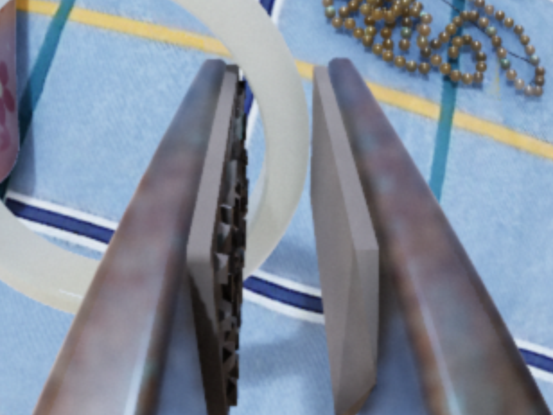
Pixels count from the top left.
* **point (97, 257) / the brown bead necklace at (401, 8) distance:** 151 millimetres
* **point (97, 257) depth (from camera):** 184 millimetres
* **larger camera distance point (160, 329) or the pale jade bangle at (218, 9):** the pale jade bangle at (218, 9)
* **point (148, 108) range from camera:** 195 millimetres
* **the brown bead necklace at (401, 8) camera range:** 207 millimetres
